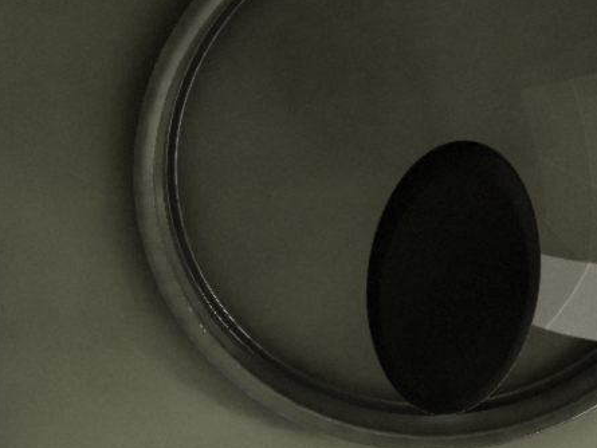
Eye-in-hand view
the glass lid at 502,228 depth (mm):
184
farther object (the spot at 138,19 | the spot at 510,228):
spot at 138,19
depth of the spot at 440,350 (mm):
197
